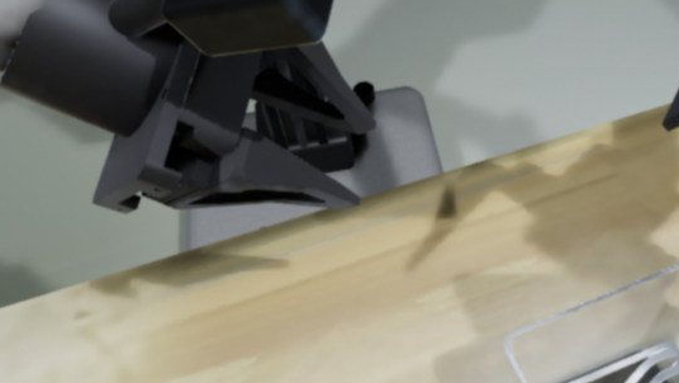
I'd like to know which is nearer the camera: the spot at column 195, row 56 or the slotted tray insert @ column 674, row 353. the spot at column 195, row 56
I'd like to know which is nearer the camera: the spot at column 150, row 140 or the spot at column 322, row 110. the spot at column 150, row 140
I'd like to know which is nearer the camera: the spot at column 307, row 147 or the spot at column 100, row 126. the spot at column 100, row 126
Could you estimate how far the spot at column 270, row 56 is from the camera? 26.0cm
Looking at this photo, what's the depth of the spot at column 100, row 197? 24.4cm
